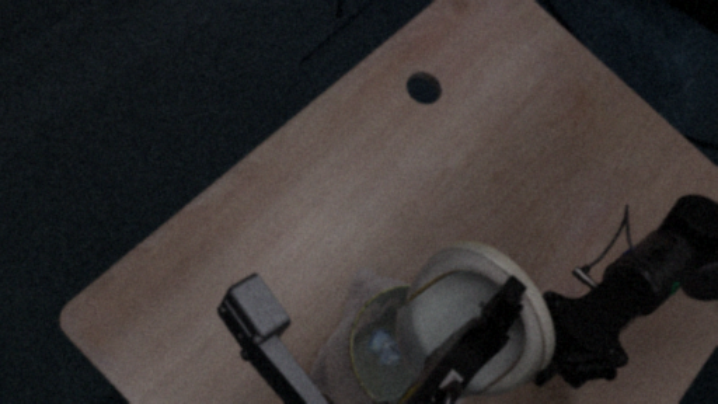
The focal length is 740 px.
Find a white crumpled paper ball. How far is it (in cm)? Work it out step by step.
Position in the image: (379, 344)
Edges: (373, 333), (398, 364)
Span in pixels = sqrt((398 - 373)^2 + (364 - 333)^2) = 40 px
Real span: about 4.5 cm
Depth = focal length * real span / span in pixels = 740 * 4.5 / 40 = 83.2 cm
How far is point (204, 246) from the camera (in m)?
0.874
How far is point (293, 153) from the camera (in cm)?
94.2
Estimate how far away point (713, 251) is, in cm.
74.0
